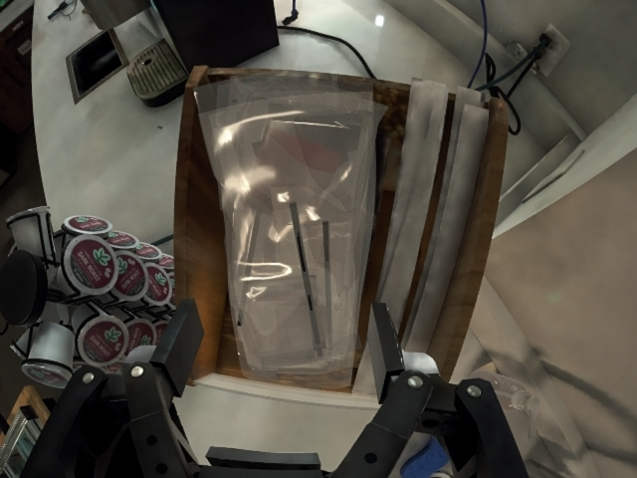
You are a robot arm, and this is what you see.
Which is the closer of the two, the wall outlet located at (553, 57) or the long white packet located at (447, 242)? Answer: the long white packet
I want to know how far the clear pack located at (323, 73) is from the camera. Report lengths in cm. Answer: roughly 14.4 cm
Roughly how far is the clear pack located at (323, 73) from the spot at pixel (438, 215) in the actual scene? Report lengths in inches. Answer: roughly 3.8 in
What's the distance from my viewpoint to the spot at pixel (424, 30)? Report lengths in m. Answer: roughly 0.685 m
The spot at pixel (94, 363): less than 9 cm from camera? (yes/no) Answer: no
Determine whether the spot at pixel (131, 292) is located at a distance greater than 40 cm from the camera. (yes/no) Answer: no
